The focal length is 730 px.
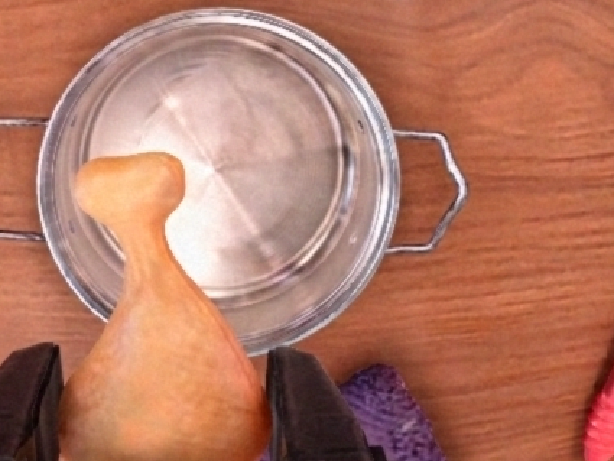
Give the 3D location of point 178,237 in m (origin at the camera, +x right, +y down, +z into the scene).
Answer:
(-0.040, 0.003, 0.228)

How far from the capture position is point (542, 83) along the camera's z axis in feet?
0.760

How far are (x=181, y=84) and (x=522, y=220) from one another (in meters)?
0.124

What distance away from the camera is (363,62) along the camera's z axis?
0.221 meters

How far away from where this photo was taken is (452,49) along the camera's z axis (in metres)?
0.224

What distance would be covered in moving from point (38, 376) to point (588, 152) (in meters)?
0.190

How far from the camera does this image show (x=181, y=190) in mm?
141

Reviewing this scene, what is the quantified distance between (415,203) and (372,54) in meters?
0.051

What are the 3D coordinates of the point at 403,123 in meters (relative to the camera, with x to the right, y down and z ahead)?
(0.031, -0.033, 0.229)

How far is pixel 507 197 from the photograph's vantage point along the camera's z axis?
242 millimetres

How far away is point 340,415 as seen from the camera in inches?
5.80

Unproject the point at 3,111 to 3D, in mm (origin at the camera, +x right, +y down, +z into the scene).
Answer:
(-94, -35, 209)

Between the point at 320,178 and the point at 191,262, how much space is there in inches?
1.92

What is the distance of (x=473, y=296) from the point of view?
0.825ft

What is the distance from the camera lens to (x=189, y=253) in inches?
9.05

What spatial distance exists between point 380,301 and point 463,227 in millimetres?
37

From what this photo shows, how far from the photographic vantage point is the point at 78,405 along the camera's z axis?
0.154 m
